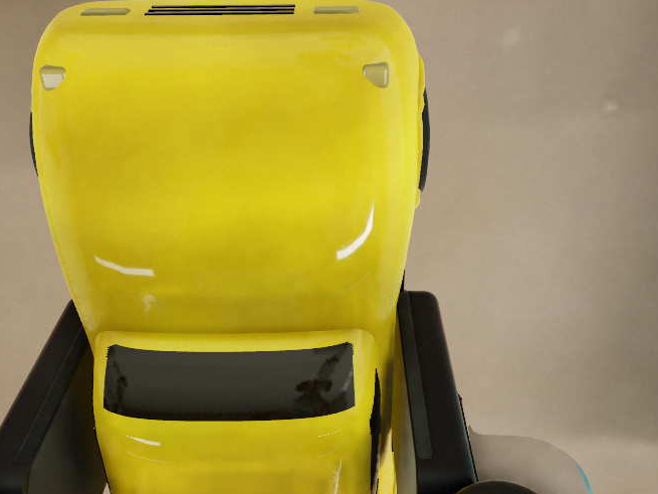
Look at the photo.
<question>Find the distance between the yellow toy car located at (247, 132) and the camera.
A) 7.3 cm
B) 11.3 cm</question>
<answer>A) 7.3 cm</answer>
<question>The point at (281, 172): less than 4 cm from camera?
A) No
B) Yes</question>
<answer>A) No</answer>
<question>What's the camera depth reading for the point at (300, 20)?
A) 11.3 cm
B) 7.4 cm
C) 3.1 cm
D) 4.8 cm</question>
<answer>B) 7.4 cm</answer>
<question>Depth of the point at (547, 481) from the viewer?
A) 35.5 cm
B) 16.4 cm
C) 7.6 cm</question>
<answer>C) 7.6 cm</answer>
<question>camera to the point at (240, 90) distance pls
A) 4.6 cm
B) 7.2 cm
C) 3.0 cm</question>
<answer>B) 7.2 cm</answer>
<question>Range to the point at (246, 45)?
A) 7.1 cm
B) 17.2 cm
C) 11.1 cm</question>
<answer>A) 7.1 cm</answer>
